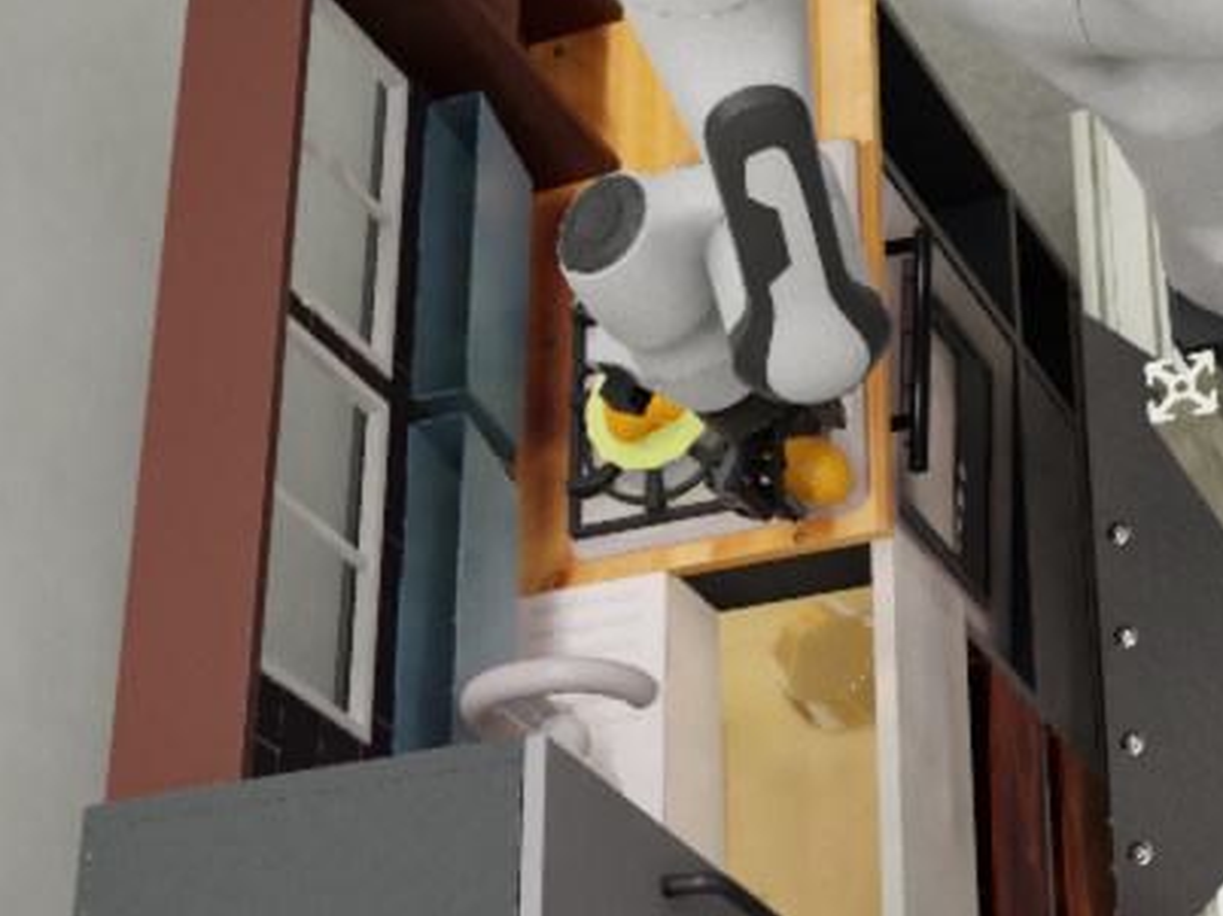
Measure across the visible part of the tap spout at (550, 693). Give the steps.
True span ≈ 13.1 cm
Edge pixels: (459, 712), (647, 674)
Span in the image = √((647 − 459)² + (712 − 674)²) = 192 px
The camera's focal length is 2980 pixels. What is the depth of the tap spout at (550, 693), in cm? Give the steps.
Distance from the camera = focal length × true span ÷ span in the image = 2980 × 13.1 ÷ 192 = 203.3 cm
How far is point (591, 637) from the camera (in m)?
2.198
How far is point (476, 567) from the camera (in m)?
2.103
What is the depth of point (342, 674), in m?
2.888
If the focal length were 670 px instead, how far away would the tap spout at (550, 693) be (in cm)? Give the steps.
Distance from the camera = focal length × true span ÷ span in the image = 670 × 13.1 ÷ 192 = 45.7 cm
